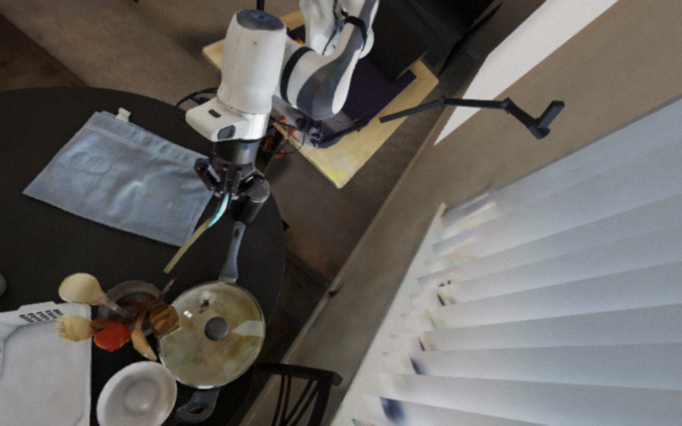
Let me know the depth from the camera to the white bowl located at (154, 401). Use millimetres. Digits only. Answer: 821
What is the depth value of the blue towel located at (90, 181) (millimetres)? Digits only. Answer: 946
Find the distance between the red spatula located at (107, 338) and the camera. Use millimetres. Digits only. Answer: 677
